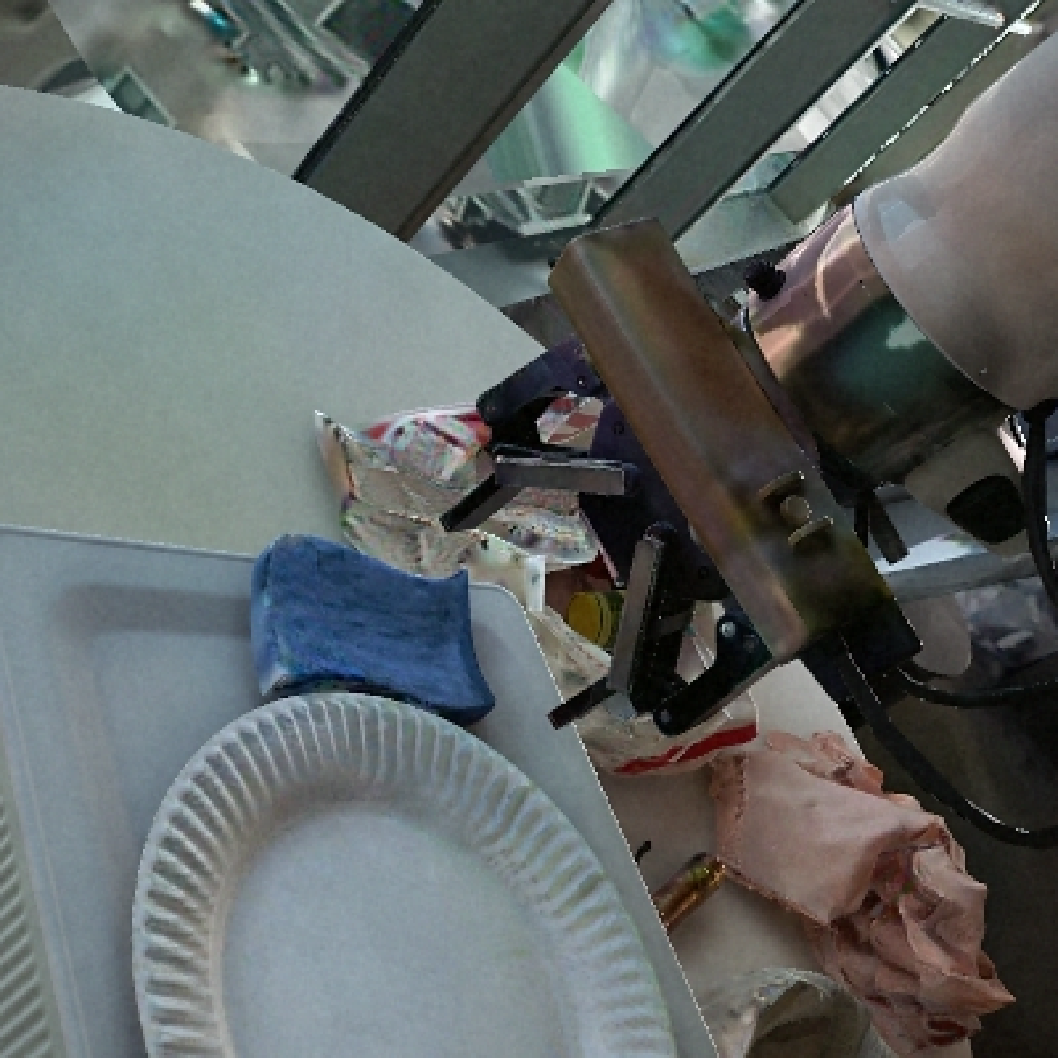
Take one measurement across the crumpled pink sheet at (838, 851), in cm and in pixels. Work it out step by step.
True span: about 22.4 cm
Edges: (741, 751), (991, 1009)
Span in the image = sqrt((991 - 741)^2 + (1009 - 751)^2) = 359 px
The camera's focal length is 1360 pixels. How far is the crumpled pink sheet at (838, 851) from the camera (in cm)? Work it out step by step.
Depth = focal length * true span / span in the image = 1360 * 22.4 / 359 = 84.9 cm
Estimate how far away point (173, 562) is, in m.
0.504
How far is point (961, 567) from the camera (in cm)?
149.4
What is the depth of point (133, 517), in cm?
73.8
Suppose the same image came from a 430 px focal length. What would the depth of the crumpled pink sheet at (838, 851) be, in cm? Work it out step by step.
Depth = focal length * true span / span in the image = 430 * 22.4 / 359 = 26.8 cm
